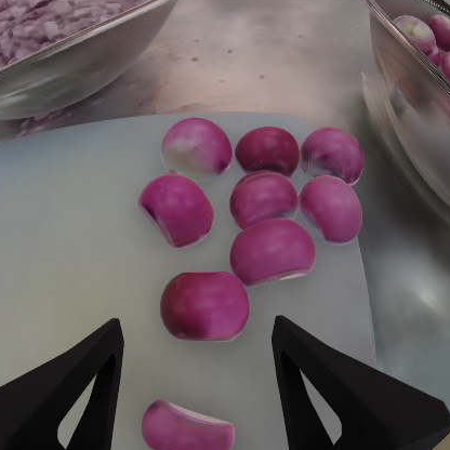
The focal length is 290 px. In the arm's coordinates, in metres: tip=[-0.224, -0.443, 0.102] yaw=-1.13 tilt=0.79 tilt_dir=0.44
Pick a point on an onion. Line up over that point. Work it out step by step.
Onion: pixel (222, 299)
Spot straight below the gripper: (197, 332)
Gap right in the image ≈ 0.012 m
Gap up in the image ≈ 0.016 m
Image right, in the arm's axes = (cos(yaw), sin(yaw)) = (cos(-1.13), sin(-1.13)) = (0.427, -0.904)
Image up, in the arm's axes = (-sin(yaw), cos(yaw)) = (0.904, 0.427)
Move = gap right × image right + gap up × image up = 0.012 × (0.427, -0.904) + 0.016 × (0.904, 0.427) = (0.020, -0.004) m
Goal = tip + move = (-0.224, -0.443) + (0.020, -0.004) = (-0.204, -0.447) m
Length of the move = √(0.020² + (-0.004)²) = 0.02040 m
Lined up before moving (within 0.02 m)? 0.02040 ≥ 0.02, so no
